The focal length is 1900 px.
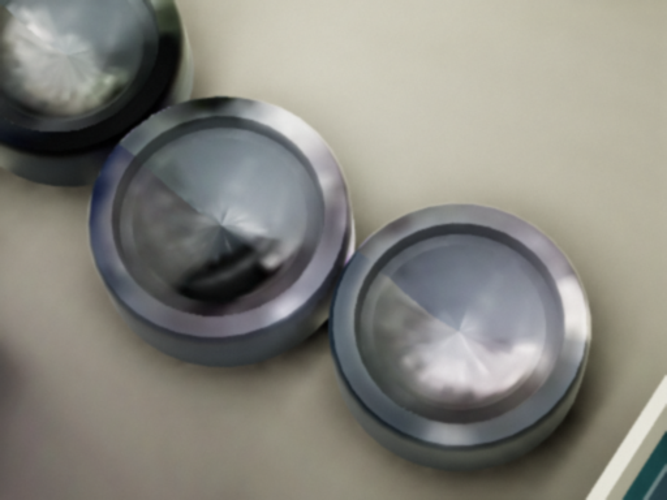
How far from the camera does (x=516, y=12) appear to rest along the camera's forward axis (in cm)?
45.0

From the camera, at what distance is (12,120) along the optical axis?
42.7 cm

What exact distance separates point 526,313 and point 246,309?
60 millimetres

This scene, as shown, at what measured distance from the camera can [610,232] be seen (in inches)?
16.92

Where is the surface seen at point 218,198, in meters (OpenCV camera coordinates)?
(-0.026, -0.011, 0.423)

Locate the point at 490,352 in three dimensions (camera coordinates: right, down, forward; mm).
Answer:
(34, 22, 408)

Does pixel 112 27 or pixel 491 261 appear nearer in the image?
pixel 491 261

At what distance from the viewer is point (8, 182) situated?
44.1cm

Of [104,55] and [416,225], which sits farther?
[104,55]

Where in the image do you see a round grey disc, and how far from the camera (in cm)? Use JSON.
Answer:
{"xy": [440, 333], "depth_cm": 40.9}

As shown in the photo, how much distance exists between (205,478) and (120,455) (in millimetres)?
20

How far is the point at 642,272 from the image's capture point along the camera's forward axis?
1.398ft

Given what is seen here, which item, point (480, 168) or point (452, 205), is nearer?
point (452, 205)

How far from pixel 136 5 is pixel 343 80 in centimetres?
5.1

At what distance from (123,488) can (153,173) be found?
7.0cm

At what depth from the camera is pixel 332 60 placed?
0.45 metres

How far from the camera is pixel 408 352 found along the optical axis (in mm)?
407

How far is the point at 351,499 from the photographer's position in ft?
1.35
